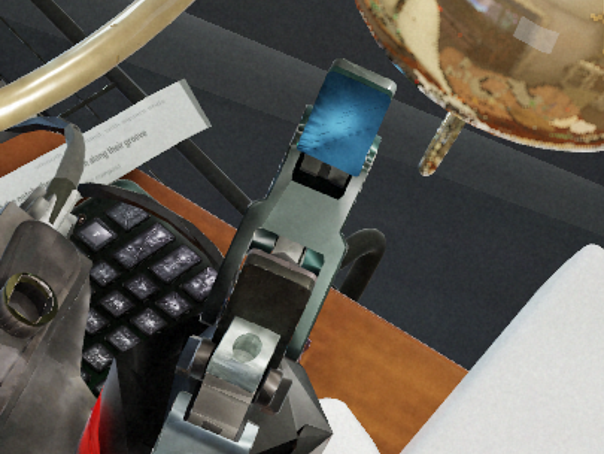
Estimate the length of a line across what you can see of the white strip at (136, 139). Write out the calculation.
Physical size ~ 3.0 cm
Endpoints: (121, 112), (148, 159)
Apparent size = sqrt((148 - 121)**2 + (159 - 112)**2) = 54 px
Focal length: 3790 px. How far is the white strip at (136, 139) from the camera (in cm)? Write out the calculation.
Distance from the camera = focal length * physical size / apparent size = 3790 * 3.0 / 54 = 210.6 cm
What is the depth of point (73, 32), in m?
2.693
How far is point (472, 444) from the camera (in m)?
1.774
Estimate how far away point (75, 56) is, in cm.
90.8
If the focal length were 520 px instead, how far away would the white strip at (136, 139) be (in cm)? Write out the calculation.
Distance from the camera = focal length * physical size / apparent size = 520 * 3.0 / 54 = 28.9 cm
